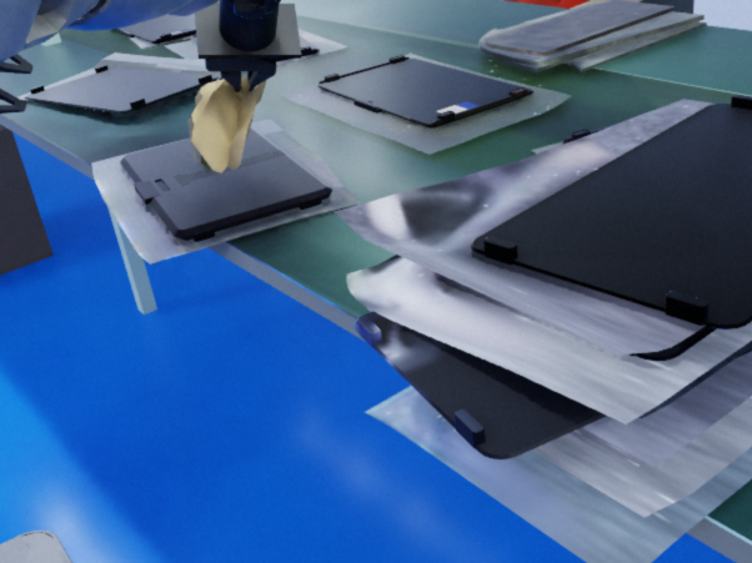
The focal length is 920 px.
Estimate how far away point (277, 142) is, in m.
1.331
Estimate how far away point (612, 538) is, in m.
0.581
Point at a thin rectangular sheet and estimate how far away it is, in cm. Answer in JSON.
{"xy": [385, 125], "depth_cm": 134.3}
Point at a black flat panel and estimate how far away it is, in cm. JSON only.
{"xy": [404, 78], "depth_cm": 152.3}
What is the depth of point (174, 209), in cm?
110.9
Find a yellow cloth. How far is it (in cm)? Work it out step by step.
Pixel: (220, 106)
Opposite edges: (192, 112), (249, 131)
Size in pixels = √((249 − 192)² + (131 − 112)²) = 60 px
Actual size ≈ 6.1 cm
Depth = focal length × actual size ÷ size in pixels = 920 × 6.1 ÷ 60 = 93.5 cm
